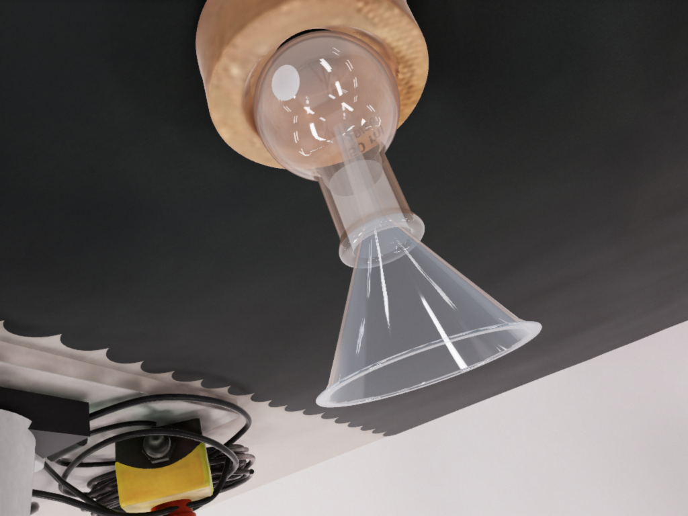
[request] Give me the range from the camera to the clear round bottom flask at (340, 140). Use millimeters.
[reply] 181
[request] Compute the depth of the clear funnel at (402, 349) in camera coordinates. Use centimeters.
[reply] 13.6
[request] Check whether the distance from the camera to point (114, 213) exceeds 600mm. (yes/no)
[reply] no
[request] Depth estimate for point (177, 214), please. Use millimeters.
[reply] 288
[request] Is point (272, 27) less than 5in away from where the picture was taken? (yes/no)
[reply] no
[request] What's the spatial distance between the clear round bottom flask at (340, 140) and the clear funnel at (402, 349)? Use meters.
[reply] 0.074
